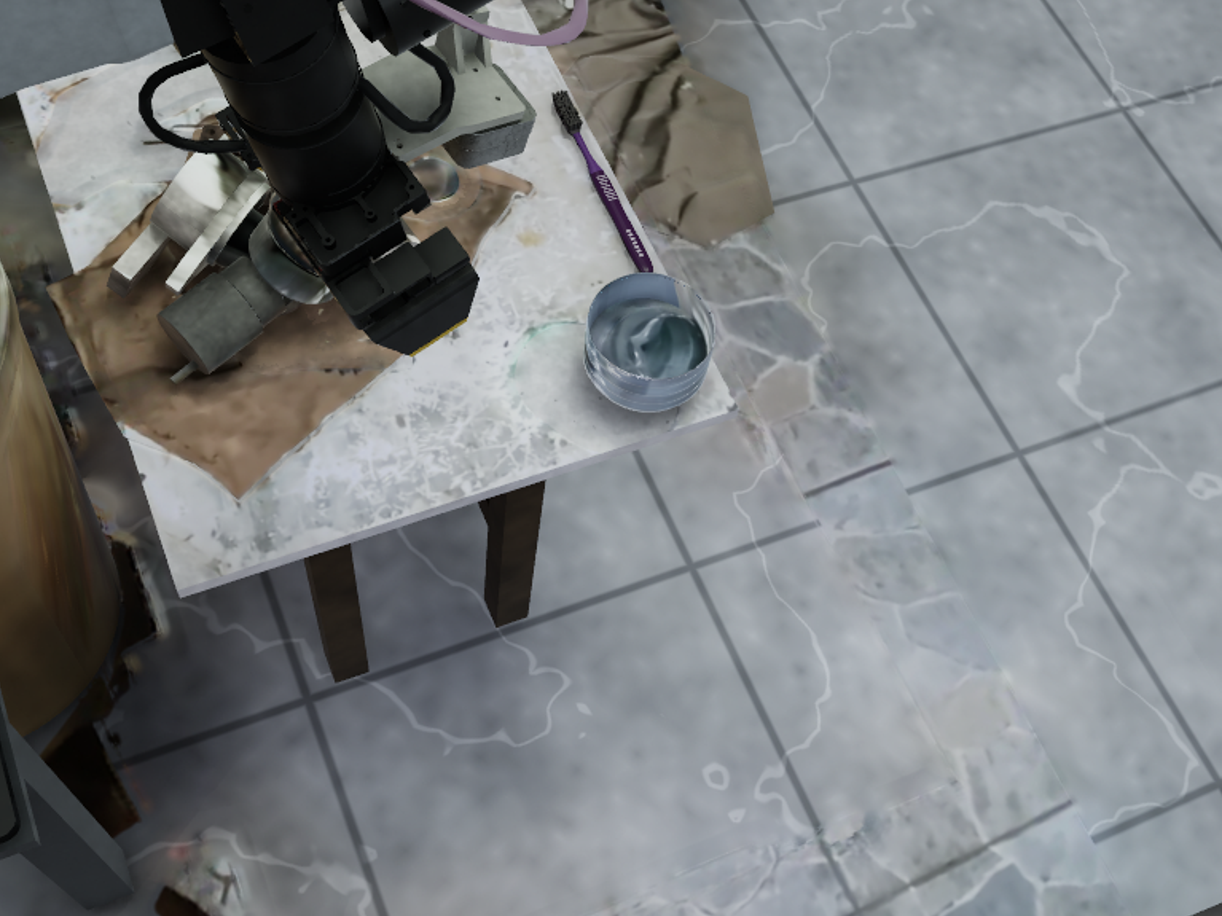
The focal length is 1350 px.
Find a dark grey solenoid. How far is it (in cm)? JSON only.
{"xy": [203, 335], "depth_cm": 89.9}
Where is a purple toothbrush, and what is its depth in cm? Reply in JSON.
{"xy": [615, 207], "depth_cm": 103.5}
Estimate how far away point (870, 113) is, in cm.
176.7
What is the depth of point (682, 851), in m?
1.309
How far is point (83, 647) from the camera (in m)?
1.259
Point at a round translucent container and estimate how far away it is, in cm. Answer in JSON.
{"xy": [665, 335], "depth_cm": 96.3}
